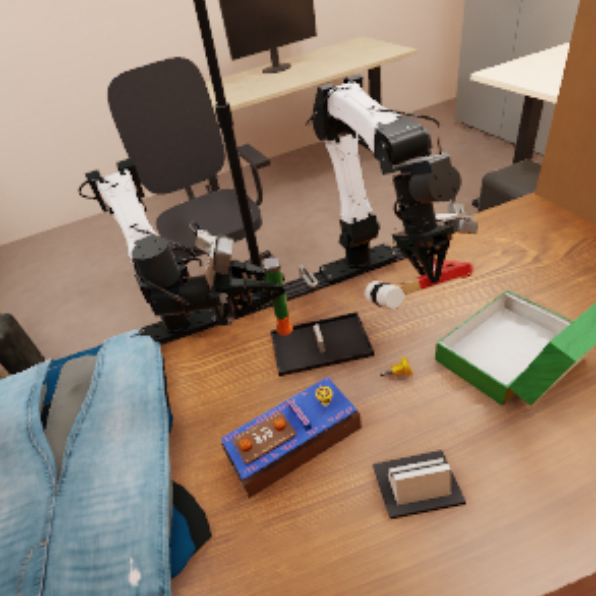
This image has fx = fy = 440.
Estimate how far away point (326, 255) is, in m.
2.498
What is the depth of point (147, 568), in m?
0.666
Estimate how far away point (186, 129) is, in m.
2.081
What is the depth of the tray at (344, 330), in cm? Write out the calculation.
Physical size: about 21.0 cm
Edges: (274, 353), (365, 333)
Size in the image = sqrt((365 - 274)^2 + (353 - 333)^2) = 93 px
Depth = focal length * physical size / size in the image = 440 * 21.0 / 93 = 99.4 cm
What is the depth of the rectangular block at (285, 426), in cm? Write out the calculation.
Physical size: about 23.2 cm
Edges: (231, 459), (343, 392)
Size in the image = sqrt((343 - 231)^2 + (459 - 392)^2) = 131 px
Depth = focal length * physical size / size in the image = 440 * 23.2 / 131 = 77.9 cm
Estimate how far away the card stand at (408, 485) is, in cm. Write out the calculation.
Physical size: about 12.3 cm
Edges: (380, 492), (455, 476)
Size in the image = sqrt((455 - 380)^2 + (492 - 476)^2) = 77 px
Depth = focal length * physical size / size in the image = 440 * 12.3 / 77 = 70.3 cm
